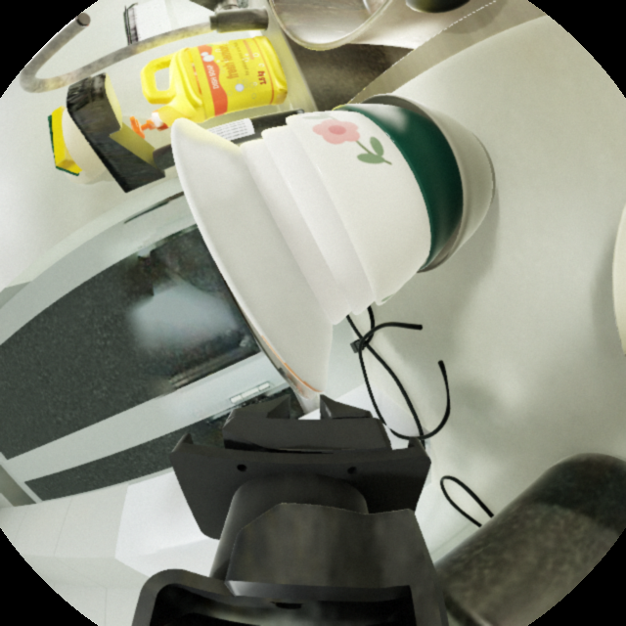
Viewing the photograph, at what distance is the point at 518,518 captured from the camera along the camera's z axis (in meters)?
0.10

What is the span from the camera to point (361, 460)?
0.268 ft

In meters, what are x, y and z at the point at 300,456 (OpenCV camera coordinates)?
(-0.004, 0.052, 0.085)

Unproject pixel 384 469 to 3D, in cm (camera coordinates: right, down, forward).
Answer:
(2.6, 5.7, 8.1)

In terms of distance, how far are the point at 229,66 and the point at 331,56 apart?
6.14 inches

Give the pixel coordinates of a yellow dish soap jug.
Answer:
(196, 79)

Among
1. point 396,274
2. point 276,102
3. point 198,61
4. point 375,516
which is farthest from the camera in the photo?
point 276,102

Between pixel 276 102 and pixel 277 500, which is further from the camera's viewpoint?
pixel 276 102

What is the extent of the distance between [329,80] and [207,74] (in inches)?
7.08

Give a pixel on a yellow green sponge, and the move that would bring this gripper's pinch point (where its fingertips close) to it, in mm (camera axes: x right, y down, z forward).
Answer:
(71, 168), offset (-364, -288, 48)

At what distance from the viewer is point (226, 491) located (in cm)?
8.4

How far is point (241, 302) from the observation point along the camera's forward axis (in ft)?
0.26

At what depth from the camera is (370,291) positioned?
0.13m

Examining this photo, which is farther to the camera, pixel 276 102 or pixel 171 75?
pixel 276 102

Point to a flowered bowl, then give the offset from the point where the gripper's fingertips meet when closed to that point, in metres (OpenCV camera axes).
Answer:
(335, 144), offset (0.015, -0.136, -0.093)

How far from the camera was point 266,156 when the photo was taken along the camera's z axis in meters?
0.10

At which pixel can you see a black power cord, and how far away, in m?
[383,364], 0.432 m

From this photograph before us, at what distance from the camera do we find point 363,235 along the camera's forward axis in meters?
0.10

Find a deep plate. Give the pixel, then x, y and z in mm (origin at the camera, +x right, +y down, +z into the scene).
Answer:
(225,201), at (-31, -39, 83)

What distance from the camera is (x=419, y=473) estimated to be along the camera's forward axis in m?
0.08

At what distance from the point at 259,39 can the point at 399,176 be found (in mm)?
444
